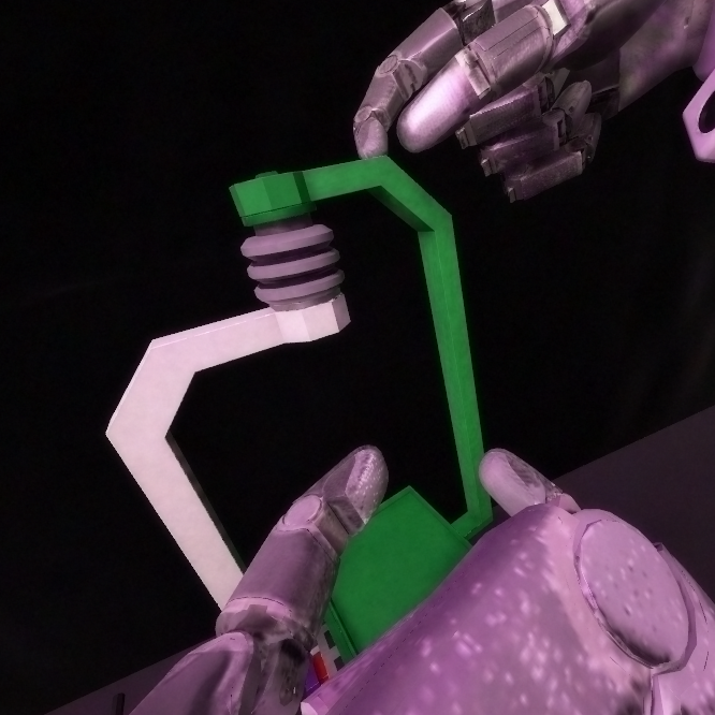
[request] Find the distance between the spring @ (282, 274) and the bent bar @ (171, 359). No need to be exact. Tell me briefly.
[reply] The straight-line distance between the spring @ (282, 274) and the bent bar @ (171, 359) is 2 in.
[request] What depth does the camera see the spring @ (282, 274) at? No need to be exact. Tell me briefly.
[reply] Measured from the camera, the spring @ (282, 274) is 6 in away.
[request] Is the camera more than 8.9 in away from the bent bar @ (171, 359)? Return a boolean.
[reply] False
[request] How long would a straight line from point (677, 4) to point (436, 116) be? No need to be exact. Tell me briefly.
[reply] Point (436, 116) lies at a distance from point (677, 4) of about 5 in.
